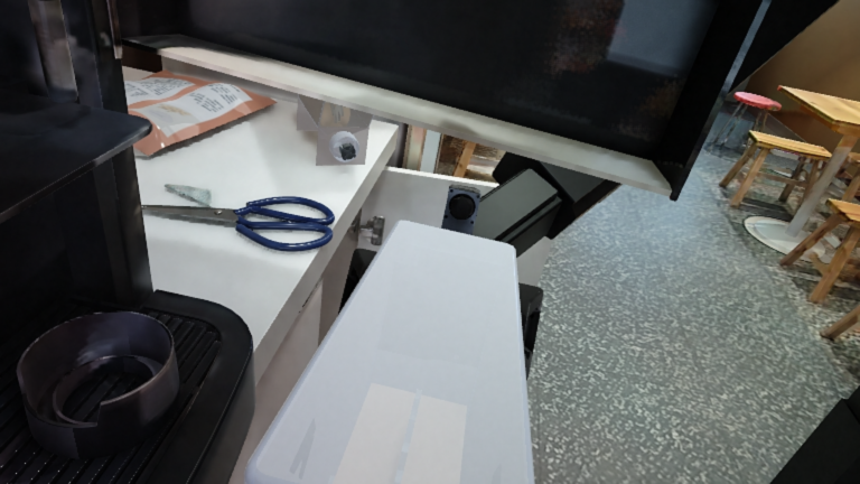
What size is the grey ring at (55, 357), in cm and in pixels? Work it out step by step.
Actual size ≈ 7.9 cm
Opposite edges: (85, 314), (117, 453)
Size in pixels = √((117 − 85)² + (453 − 314)²) = 143 px
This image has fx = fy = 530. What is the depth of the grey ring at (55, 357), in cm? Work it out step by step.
Depth = focal length × actual size ÷ size in pixels = 530 × 7.9 ÷ 143 = 29.3 cm
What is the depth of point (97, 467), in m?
0.262
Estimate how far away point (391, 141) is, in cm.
86.5
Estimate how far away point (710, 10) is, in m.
0.231
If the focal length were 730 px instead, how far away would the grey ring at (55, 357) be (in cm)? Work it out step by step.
Depth = focal length × actual size ÷ size in pixels = 730 × 7.9 ÷ 143 = 40.3 cm
